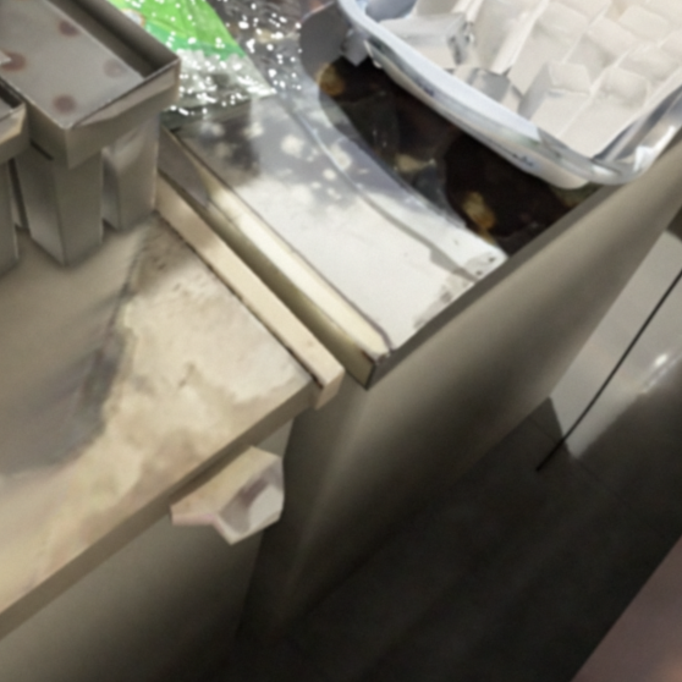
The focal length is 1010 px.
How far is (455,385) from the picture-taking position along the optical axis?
44.69 inches

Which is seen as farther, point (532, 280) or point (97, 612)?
point (532, 280)

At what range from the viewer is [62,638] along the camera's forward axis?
0.85 metres

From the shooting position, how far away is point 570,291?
48.89 inches

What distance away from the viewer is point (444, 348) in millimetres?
959

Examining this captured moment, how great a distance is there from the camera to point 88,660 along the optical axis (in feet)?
3.16

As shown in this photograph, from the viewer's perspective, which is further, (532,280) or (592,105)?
(532,280)

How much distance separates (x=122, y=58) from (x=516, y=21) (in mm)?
356

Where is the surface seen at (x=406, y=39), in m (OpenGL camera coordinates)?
(0.061, 0.281, -0.919)

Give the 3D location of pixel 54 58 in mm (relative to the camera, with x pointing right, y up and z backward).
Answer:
(-200, 198, -700)

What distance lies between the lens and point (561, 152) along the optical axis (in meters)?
0.84

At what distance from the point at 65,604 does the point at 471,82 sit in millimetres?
563

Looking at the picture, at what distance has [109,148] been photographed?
73.2cm

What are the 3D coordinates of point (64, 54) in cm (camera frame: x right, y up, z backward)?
(-19.4, 20.1, -70.3)

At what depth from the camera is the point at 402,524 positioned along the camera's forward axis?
1.68 metres

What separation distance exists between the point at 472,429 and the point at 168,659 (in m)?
0.53

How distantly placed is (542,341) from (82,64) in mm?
829

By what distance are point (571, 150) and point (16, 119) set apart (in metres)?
0.46

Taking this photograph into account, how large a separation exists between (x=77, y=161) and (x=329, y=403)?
1.139 ft

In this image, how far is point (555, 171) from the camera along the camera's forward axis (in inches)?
35.55
